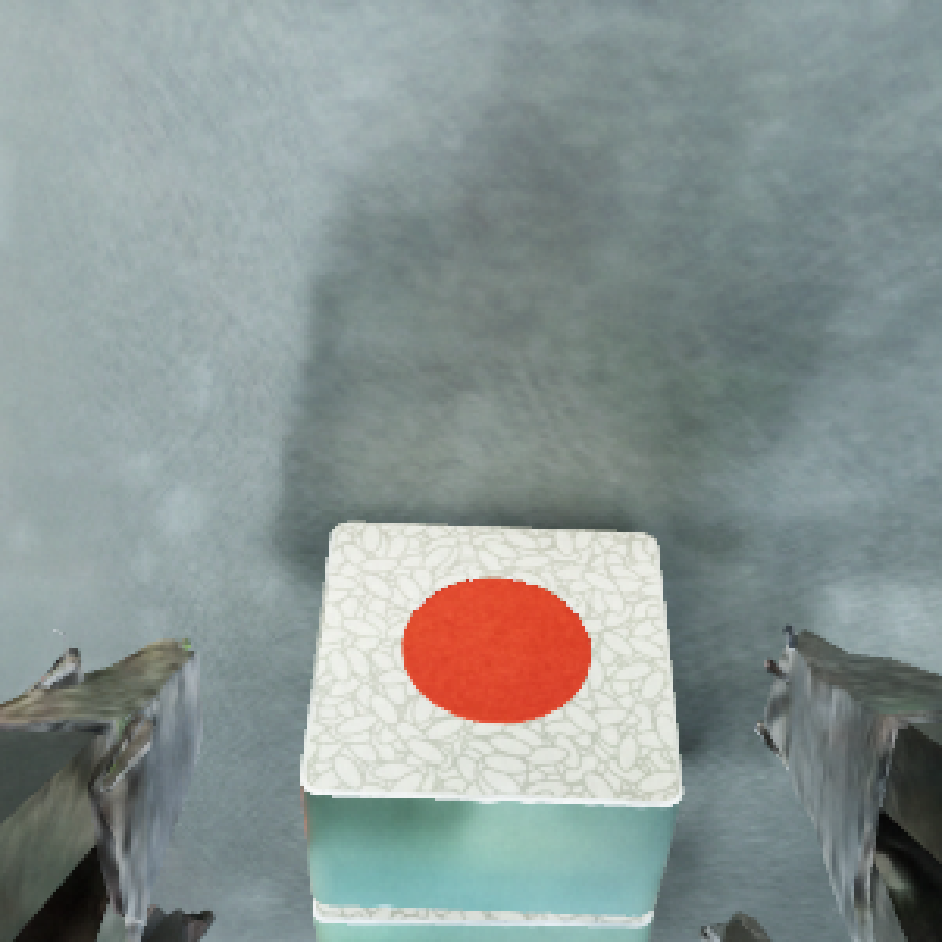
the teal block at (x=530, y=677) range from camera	14.0 cm
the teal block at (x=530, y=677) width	3.6 cm
